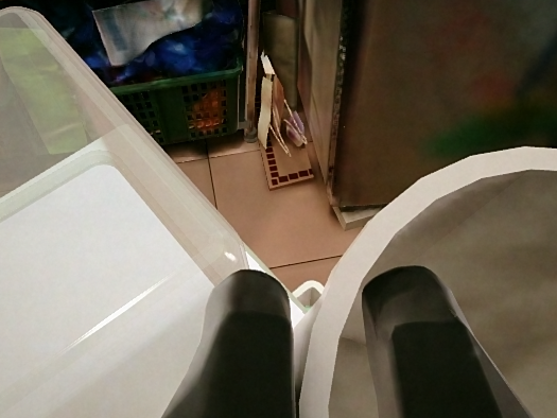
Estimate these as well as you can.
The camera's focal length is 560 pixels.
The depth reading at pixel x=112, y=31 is 99.7 centimeters.
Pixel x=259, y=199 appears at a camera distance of 122.8 centimeters.
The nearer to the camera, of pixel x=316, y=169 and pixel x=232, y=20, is pixel x=232, y=20.
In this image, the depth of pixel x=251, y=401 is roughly 5.8 centimeters.
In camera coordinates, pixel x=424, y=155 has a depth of 102.2 centimeters.
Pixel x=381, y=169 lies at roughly 104.4 centimeters from the camera.
